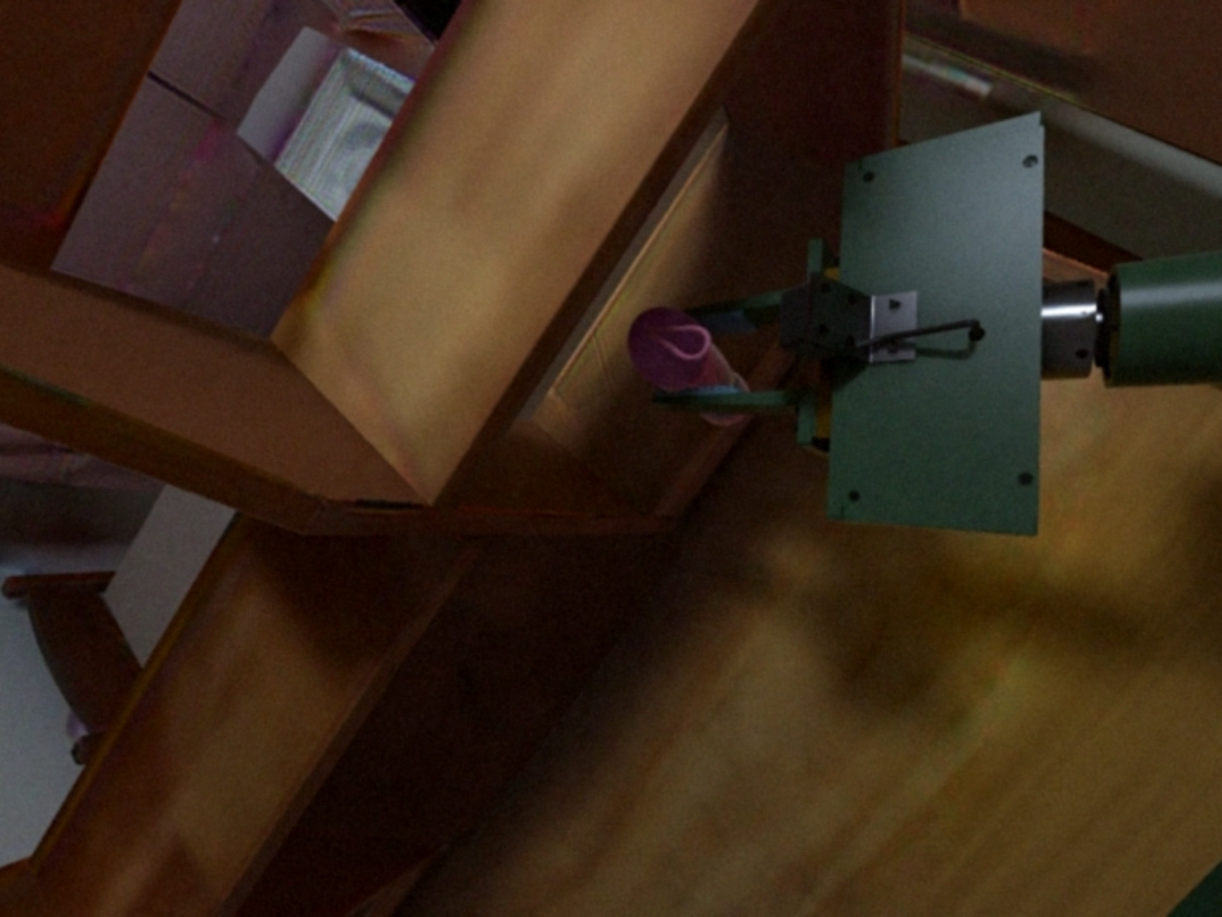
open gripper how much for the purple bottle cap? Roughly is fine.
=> 4 cm
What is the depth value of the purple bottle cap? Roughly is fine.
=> 25 cm
